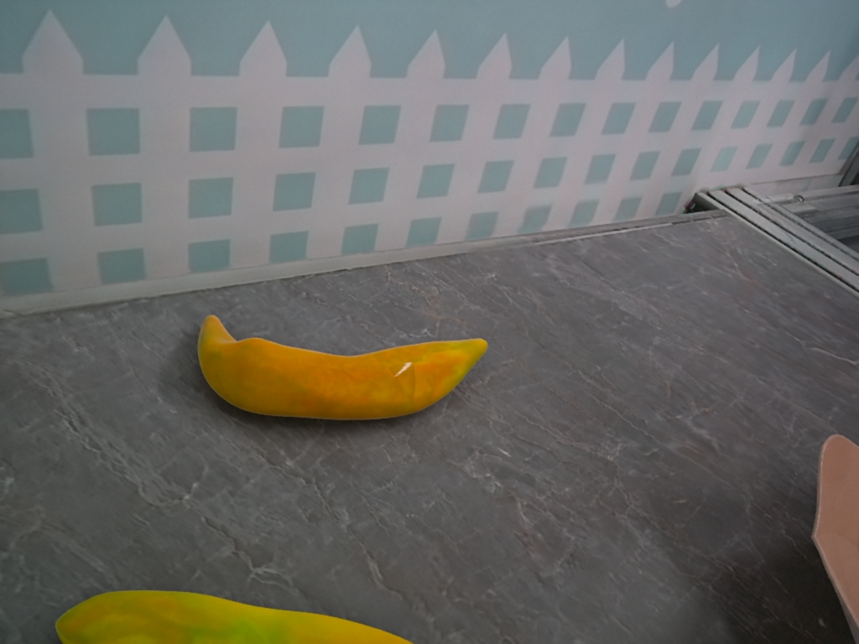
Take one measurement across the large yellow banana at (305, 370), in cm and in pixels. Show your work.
Actual span ≈ 14.5 cm
Edges: (199, 361), (457, 384)
Span in pixels = sqrt((457 - 199)^2 + (384 - 361)^2) = 259 px
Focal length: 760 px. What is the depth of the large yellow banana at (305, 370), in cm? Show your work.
Depth = focal length * actual span / span in pixels = 760 * 14.5 / 259 = 42.5 cm
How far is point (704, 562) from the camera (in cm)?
38.7
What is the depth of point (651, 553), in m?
0.385
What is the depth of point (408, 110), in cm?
55.2
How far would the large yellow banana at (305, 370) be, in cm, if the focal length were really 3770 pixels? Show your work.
Depth = focal length * actual span / span in pixels = 3770 * 14.5 / 259 = 211.1 cm
